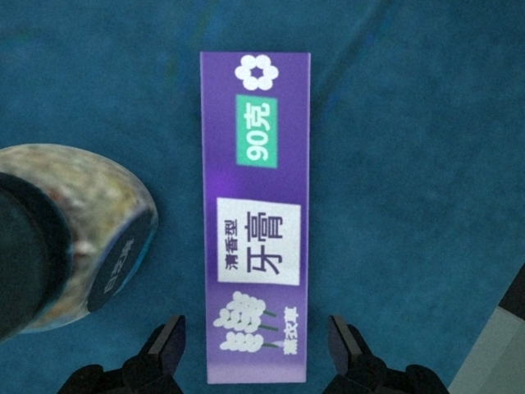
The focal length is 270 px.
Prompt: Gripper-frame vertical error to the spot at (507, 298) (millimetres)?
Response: Down: 43 millimetres.

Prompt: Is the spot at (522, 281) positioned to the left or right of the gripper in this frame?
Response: Right.

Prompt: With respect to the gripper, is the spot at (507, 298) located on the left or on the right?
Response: Right.

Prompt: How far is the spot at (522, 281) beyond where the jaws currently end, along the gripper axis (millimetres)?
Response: 121 millimetres.

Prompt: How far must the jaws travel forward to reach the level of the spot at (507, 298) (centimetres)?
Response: 12.4 centimetres.

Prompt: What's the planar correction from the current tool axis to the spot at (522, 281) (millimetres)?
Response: Right: 283 millimetres, down: 24 millimetres.

